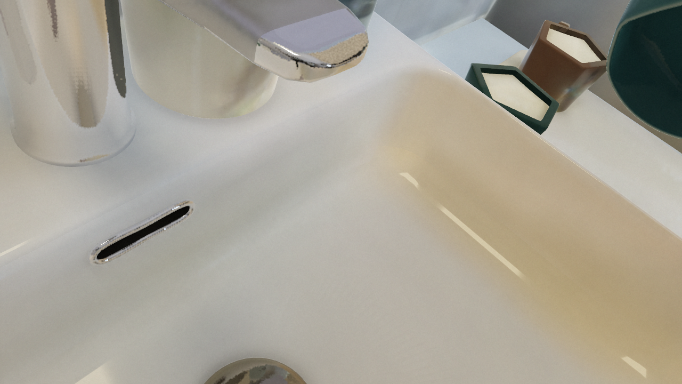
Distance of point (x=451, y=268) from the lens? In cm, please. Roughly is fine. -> 35 cm
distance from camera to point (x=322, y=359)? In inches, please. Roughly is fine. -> 11 in
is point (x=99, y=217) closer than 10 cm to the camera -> no
